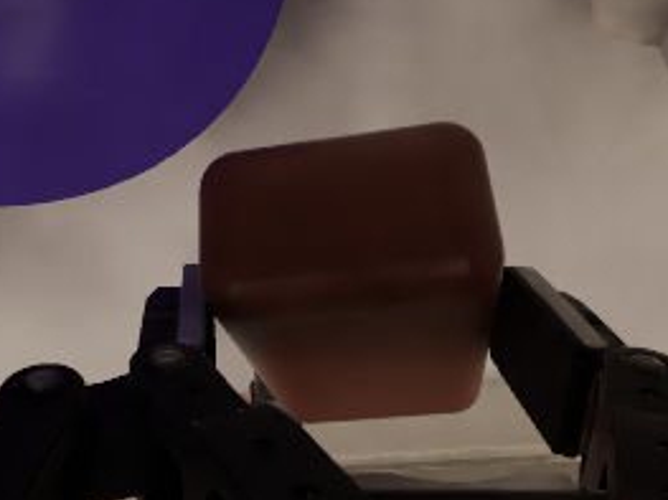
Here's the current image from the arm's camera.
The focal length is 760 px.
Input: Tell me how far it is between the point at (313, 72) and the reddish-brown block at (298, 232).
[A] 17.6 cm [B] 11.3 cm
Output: [A]
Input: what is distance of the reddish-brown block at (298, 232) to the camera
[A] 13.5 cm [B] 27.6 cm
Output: [A]
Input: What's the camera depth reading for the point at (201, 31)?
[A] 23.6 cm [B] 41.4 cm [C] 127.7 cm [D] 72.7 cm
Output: [A]
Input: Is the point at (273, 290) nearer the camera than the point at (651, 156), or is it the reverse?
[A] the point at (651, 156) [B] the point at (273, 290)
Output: [B]
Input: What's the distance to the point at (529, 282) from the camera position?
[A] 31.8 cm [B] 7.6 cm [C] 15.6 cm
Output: [C]
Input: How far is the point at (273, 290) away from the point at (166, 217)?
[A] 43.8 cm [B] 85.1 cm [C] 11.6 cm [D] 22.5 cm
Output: [D]
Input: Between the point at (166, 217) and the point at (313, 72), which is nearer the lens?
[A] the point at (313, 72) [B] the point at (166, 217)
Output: [A]
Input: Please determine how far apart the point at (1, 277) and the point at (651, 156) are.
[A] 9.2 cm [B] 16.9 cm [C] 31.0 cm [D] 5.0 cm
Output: [C]
